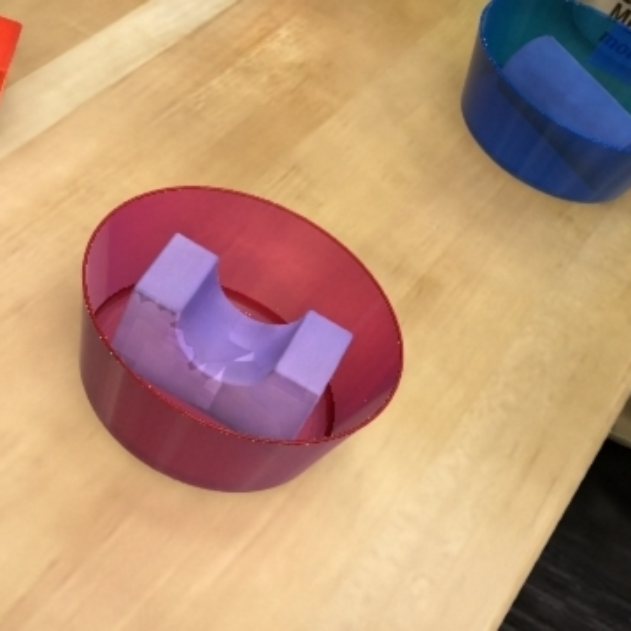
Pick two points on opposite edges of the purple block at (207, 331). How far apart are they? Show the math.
Physical size ≈ 7.5 cm
Endpoints: (133, 289), (320, 397)
Apparent size = sqrt((320 - 133)^2 + (397 - 289)^2) = 216 px
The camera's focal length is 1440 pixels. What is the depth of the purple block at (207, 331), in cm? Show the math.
Distance = focal length * physical size / apparent size = 1440 * 7.5 / 216 = 50.0 cm
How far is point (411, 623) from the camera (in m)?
0.495
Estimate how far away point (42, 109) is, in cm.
61.1
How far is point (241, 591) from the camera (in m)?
0.479
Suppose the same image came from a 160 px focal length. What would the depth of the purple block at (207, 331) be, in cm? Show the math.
Distance = focal length * physical size / apparent size = 160 * 7.5 / 216 = 5.6 cm
